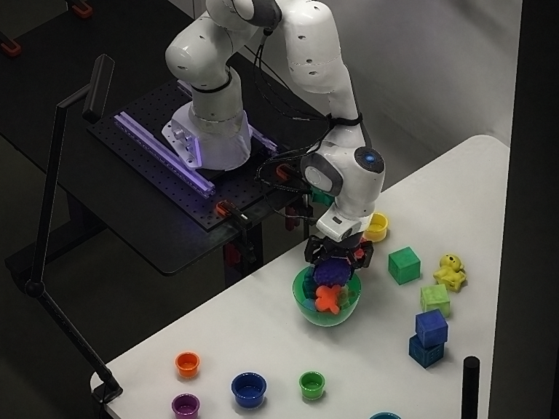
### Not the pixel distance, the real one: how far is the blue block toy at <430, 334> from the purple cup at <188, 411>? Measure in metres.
0.54 m

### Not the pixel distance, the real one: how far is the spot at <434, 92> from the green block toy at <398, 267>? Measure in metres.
0.66 m

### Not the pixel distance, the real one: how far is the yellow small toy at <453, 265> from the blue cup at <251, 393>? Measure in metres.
0.57 m

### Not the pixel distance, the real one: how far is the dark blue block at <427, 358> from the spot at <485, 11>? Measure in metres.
0.86 m

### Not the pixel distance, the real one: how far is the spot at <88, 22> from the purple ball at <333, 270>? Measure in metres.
1.10 m

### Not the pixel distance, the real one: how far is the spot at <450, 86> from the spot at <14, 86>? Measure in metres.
1.06 m

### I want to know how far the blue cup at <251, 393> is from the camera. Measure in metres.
4.18 m

